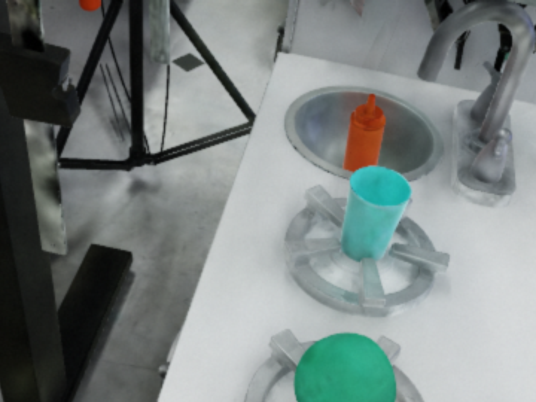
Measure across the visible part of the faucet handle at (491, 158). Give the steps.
Actual size ≈ 5.5 cm
Opposite edges: (481, 181), (507, 128)
Size in pixels = √((507 - 481)² + (181 - 128)²) = 59 px
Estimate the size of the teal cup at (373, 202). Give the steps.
Actual size ≈ 7.9 cm
Opposite edges: (348, 257), (389, 168)
Size in pixels = √((389 - 348)² + (257 - 168)²) = 98 px
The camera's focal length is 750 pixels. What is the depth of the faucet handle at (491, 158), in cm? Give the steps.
Distance = focal length · actual size / size in pixels = 750 · 5.5 / 59 = 69.9 cm
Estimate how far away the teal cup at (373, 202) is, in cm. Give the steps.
Distance = focal length · actual size / size in pixels = 750 · 7.9 / 98 = 60.5 cm
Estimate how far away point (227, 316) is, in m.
0.58
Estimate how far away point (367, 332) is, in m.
0.58
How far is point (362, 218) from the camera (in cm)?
58.3
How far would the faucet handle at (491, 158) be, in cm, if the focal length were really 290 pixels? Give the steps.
Distance = focal length · actual size / size in pixels = 290 · 5.5 / 59 = 27.0 cm
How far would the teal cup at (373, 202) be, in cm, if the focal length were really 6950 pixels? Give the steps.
Distance = focal length · actual size / size in pixels = 6950 · 7.9 / 98 = 560.3 cm
